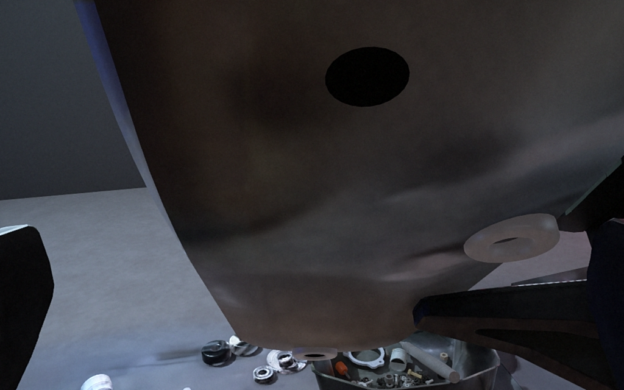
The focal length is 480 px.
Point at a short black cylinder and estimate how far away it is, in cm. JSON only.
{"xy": [214, 353], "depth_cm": 130.1}
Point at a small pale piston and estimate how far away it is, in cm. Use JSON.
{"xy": [401, 365], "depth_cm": 126.2}
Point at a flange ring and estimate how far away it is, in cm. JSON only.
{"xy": [348, 354], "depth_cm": 128.3}
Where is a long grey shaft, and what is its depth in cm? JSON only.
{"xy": [425, 359], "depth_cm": 109.2}
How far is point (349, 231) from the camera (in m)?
0.086
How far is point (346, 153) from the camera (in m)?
0.064
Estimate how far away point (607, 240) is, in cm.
7.7
